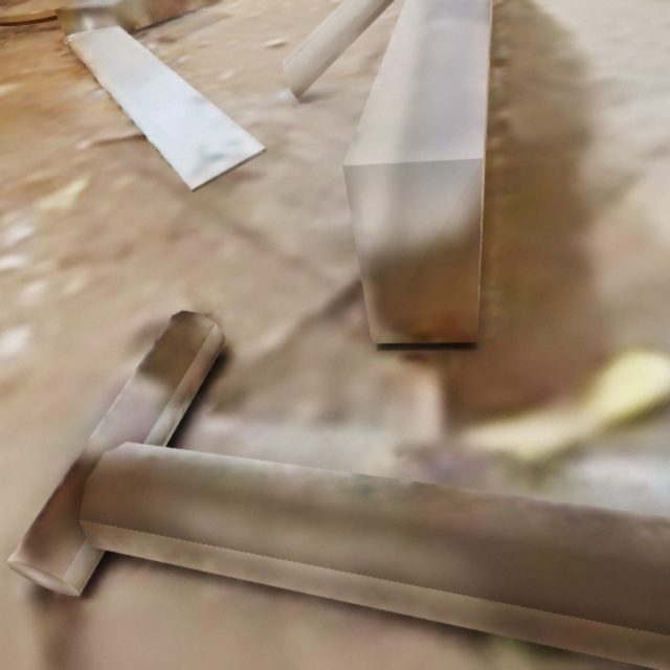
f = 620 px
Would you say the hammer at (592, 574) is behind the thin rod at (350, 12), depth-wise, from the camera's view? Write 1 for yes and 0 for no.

0

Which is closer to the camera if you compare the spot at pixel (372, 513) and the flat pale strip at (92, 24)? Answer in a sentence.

Comparing the spot at pixel (372, 513) with the flat pale strip at (92, 24), the nearer to the camera is the spot at pixel (372, 513).

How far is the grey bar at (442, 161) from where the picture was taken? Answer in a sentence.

Relative to the camera, the grey bar at (442, 161) sits at a depth of 5.2 in.

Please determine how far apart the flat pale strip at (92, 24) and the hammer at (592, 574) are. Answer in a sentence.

The segment joining the flat pale strip at (92, 24) and the hammer at (592, 574) has a length of 19.2 in.

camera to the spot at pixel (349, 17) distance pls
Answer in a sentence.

The distance between the lens and the spot at pixel (349, 17) is 10.6 in.

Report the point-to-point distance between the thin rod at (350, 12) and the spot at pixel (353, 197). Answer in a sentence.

Taking depth into account, the thin rod at (350, 12) and the spot at pixel (353, 197) are 6.5 in apart.

